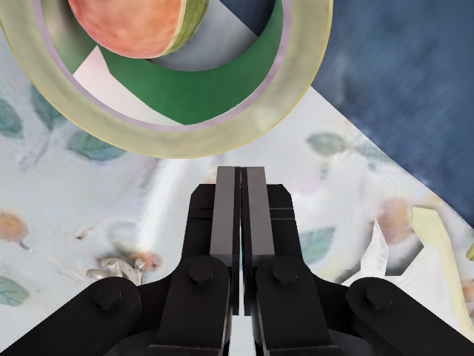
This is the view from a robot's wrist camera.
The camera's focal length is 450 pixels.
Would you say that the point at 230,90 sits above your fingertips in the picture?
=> yep
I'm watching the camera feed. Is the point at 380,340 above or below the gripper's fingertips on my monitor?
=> below
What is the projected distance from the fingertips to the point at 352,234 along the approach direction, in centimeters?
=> 8.4
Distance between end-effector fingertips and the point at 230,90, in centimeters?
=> 5.7
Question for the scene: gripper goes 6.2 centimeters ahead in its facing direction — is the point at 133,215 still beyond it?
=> yep
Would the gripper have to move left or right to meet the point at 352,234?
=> right
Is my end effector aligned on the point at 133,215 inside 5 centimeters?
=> nope
